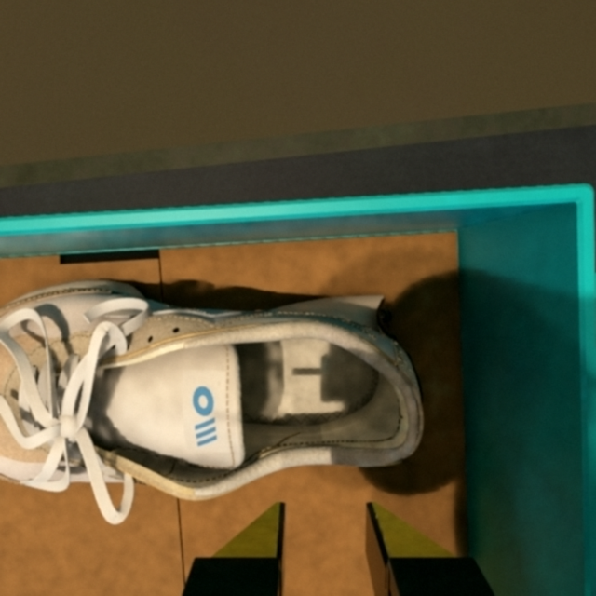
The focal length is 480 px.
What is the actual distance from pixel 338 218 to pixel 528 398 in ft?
0.44

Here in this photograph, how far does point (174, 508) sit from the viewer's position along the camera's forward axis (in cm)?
33.1

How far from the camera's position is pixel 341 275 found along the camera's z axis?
321 mm

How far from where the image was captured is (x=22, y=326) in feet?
0.87

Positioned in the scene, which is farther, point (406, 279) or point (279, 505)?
point (406, 279)

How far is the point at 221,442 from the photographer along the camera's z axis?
224mm

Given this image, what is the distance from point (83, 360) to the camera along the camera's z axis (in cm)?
22.0

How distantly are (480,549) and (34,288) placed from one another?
34.3 centimetres

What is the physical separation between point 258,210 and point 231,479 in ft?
0.42

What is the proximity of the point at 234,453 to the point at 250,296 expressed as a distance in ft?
0.40

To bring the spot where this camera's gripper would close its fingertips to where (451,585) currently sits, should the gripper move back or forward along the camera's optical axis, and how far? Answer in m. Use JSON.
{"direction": "back", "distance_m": 0.047}

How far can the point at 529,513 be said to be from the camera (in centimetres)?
24.4

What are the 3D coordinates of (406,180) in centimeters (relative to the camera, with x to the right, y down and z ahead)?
(7.4, -8.0, 32.6)

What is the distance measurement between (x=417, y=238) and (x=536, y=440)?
0.14m

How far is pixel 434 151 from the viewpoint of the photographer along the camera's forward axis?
0.33 meters

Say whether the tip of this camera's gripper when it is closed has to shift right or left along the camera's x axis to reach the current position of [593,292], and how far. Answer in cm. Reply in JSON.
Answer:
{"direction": "right", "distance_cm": 10.9}

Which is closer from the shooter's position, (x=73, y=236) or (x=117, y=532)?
(x=73, y=236)

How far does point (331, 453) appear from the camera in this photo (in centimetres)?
24.2

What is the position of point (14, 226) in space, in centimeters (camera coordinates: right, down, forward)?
(-10.9, -2.7, 18.5)

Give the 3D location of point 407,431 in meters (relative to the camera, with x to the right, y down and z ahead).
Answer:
(0.045, 0.055, 0.199)

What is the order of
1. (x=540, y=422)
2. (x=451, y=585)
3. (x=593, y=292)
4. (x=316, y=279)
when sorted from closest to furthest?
(x=451, y=585), (x=593, y=292), (x=540, y=422), (x=316, y=279)

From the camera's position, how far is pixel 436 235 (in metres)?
0.32

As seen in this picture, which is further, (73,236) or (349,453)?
(349,453)

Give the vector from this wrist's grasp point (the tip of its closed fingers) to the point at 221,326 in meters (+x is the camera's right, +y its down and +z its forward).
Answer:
(-0.043, -0.056, 0.074)

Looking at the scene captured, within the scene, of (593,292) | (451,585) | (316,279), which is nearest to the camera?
(451,585)

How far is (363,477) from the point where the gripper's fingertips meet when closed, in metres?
0.19

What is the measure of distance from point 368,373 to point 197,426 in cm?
11.5
